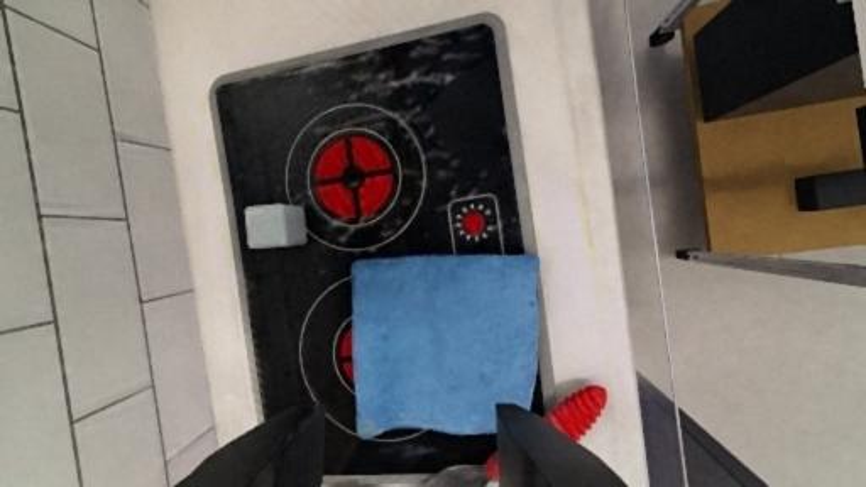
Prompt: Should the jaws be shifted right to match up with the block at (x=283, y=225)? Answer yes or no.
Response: no

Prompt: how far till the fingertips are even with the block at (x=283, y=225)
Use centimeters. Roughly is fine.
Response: 7 centimeters

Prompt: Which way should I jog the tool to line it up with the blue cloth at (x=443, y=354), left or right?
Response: right

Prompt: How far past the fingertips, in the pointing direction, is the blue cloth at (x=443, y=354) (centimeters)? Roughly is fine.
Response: 8 centimeters

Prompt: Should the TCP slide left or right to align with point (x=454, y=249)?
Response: right

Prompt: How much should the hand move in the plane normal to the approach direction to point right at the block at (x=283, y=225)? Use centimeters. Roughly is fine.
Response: left by 8 centimeters, then up by 8 centimeters

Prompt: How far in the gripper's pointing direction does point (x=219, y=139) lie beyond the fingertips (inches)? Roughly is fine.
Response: 4 inches

